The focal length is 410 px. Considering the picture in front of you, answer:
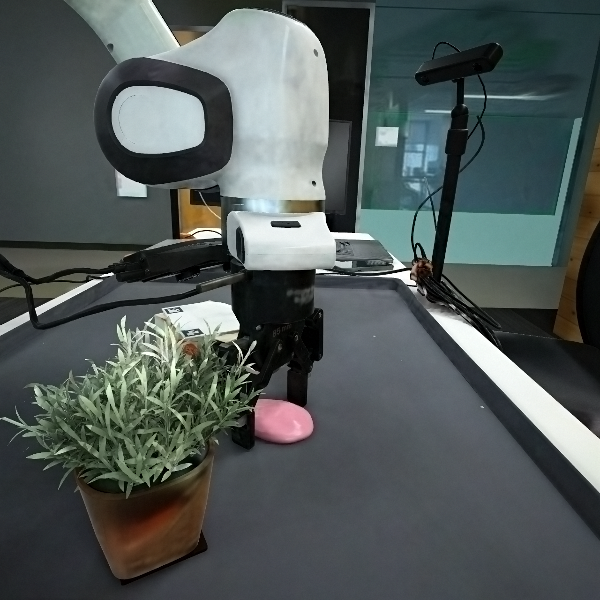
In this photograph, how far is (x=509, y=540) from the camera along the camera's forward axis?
0.922ft

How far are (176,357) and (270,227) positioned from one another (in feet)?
0.371

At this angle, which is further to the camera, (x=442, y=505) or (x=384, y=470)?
(x=384, y=470)

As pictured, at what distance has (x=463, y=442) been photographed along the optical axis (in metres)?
0.386

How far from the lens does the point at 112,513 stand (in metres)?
0.217

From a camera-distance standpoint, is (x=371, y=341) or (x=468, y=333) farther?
(x=468, y=333)

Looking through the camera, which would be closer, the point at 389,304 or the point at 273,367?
the point at 273,367

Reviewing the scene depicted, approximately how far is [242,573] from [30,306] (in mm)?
242

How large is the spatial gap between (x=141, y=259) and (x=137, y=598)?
8.93 inches

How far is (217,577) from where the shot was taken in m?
0.249

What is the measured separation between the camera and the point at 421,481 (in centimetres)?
33.3

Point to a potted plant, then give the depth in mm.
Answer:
[145, 473], 219 mm

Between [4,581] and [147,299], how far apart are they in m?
0.186

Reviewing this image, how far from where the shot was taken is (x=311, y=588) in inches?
9.62

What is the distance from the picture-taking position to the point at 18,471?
0.330 metres

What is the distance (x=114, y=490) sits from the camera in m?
0.225

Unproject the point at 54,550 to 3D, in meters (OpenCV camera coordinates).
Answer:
(-0.157, 0.160, 0.263)

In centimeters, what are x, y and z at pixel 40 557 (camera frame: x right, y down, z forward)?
(-16.3, 16.2, 25.8)
